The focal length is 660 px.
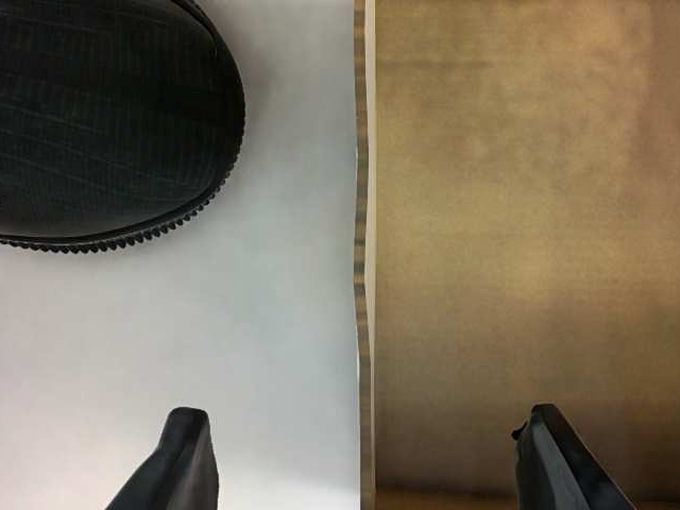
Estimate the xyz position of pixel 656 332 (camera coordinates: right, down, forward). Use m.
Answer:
(0.105, 0.026, 0.219)

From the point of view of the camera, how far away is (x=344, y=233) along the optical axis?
22.6 cm

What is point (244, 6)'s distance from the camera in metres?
0.226

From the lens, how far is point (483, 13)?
22.0cm

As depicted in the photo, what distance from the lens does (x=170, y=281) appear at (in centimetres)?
22.8

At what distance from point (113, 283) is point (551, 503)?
0.173 metres

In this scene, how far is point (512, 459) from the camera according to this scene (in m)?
0.222

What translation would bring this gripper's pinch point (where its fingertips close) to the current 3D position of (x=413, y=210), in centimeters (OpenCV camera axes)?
(2.0, -4.7, 10.6)

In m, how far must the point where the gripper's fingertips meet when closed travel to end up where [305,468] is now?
0.120

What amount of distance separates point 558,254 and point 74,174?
5.95 inches

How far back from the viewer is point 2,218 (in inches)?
7.75

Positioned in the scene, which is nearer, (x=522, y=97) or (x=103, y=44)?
(x=103, y=44)

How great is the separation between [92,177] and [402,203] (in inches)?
3.81

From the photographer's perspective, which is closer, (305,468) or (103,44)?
(103,44)

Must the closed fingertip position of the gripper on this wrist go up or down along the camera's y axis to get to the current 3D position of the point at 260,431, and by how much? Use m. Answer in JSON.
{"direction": "down", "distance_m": 0.028}

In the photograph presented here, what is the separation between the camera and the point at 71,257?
0.753ft

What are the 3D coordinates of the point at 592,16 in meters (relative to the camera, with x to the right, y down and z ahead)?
(0.083, -0.079, 0.218)

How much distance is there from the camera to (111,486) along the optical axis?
0.230 meters

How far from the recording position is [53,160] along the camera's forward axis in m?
0.179

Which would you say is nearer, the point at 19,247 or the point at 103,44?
the point at 103,44

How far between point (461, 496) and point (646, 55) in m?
0.158

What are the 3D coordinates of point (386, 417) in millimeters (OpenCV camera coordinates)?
(16, 54, 223)

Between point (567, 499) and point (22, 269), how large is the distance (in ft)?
0.655

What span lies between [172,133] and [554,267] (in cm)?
12.9

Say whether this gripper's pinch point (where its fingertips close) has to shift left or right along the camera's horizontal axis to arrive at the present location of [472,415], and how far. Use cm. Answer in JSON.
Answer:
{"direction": "right", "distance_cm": 4.0}
